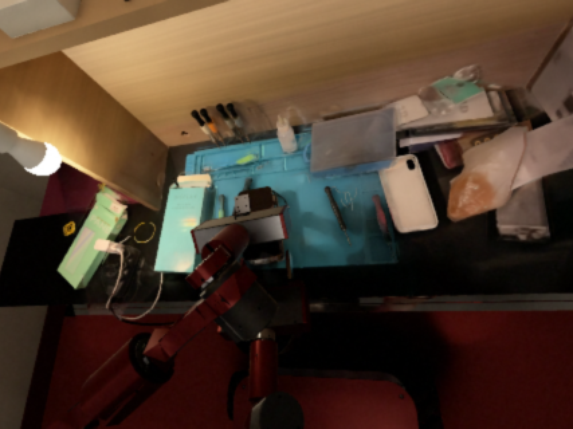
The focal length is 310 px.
Along the camera's viewing axis, the white orange bag at <485, 193> is 0.58 meters out.
In the comparison between the pale sheet at <564, 140> and the spot at <350, 363>, the closer to the camera is the pale sheet at <564, 140>.
The distance from the camera to the spot at <230, 362> comes out to 1.35 meters.
The distance from the camera to the spot at <513, 413> comes out to 1.10 meters.
Relative to the camera, the blue repair mat at <293, 174> sits at a depth of 0.73 meters.
The green card at <460, 93> sits 0.65 meters from the camera.
The spot at <451, 204> has a depth from the camera of 0.60 meters.
The z-distance from the camera to the spot at <279, 173> is 0.74 meters.
